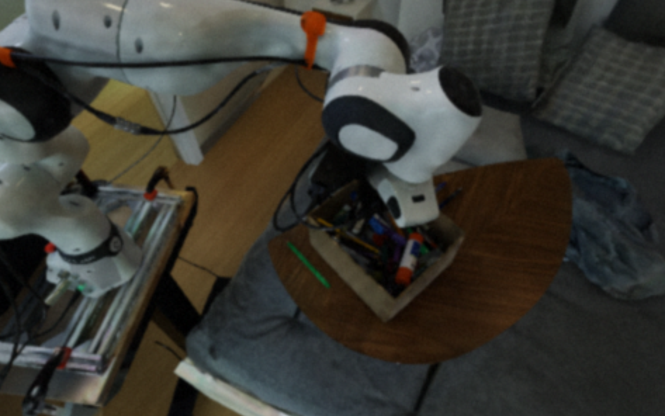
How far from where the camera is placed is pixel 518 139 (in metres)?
1.357

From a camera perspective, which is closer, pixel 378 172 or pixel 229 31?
pixel 229 31

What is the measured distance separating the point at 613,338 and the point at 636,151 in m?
0.966

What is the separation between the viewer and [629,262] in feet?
3.904

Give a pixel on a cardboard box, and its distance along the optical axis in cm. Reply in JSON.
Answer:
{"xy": [332, 252], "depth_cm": 68.4}

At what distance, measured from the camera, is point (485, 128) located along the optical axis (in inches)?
53.29

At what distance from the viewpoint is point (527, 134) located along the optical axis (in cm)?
168.4

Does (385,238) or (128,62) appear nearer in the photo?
(128,62)

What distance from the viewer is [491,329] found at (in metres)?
0.670

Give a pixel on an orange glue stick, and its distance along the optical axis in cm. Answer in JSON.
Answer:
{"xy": [415, 248], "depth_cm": 67.3}

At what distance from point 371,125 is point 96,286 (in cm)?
84.2

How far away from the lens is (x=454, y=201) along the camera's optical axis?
33.32 inches

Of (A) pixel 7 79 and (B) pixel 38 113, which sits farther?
(B) pixel 38 113

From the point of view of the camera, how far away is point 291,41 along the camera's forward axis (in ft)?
1.511

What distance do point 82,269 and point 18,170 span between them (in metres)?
0.291

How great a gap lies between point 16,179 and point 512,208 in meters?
0.974

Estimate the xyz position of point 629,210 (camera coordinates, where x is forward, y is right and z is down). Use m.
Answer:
(1.361, 1.125, 0.008)

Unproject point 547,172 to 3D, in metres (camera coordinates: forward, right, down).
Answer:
(0.901, 0.538, -0.090)

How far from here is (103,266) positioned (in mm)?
857
